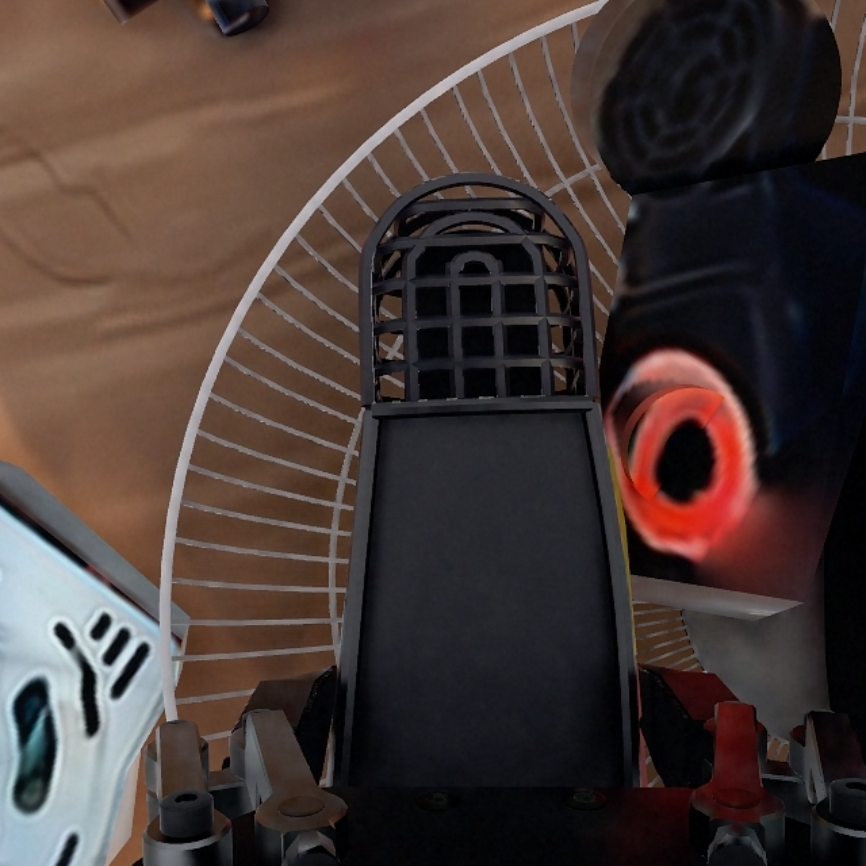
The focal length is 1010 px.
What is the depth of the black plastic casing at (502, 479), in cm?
21.7
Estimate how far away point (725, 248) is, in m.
0.23
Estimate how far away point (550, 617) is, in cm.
20.9
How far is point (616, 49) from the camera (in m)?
0.22
